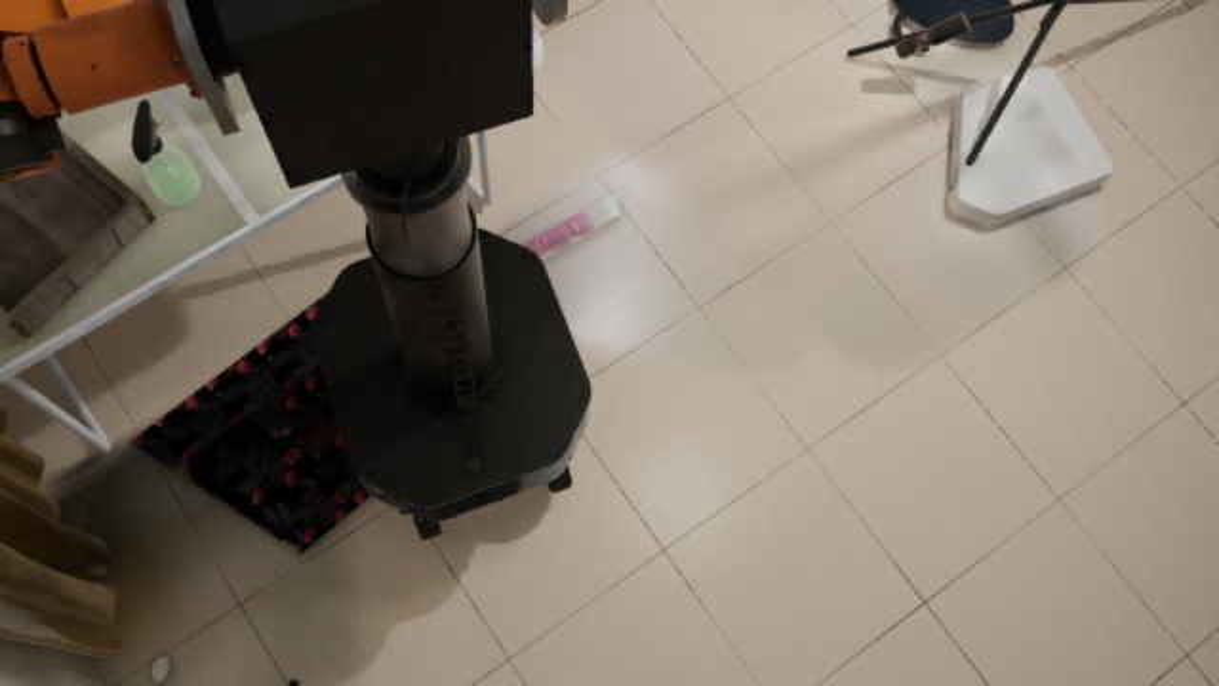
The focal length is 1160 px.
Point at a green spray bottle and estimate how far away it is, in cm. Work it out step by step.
Location: (176, 172)
Endpoints: (156, 194), (190, 160)
Size in pixels = sqrt((190 - 156)^2 + (194 - 160)^2) = 48 px
True size ≈ 7.9 cm
Distance = focal length * true size / size in pixels = 1160 * 7.9 / 48 = 190.9 cm
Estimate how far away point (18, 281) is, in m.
1.883
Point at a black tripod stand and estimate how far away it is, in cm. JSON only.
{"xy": [909, 44], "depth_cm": 278.8}
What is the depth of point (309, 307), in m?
2.644
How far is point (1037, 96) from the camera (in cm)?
287.5
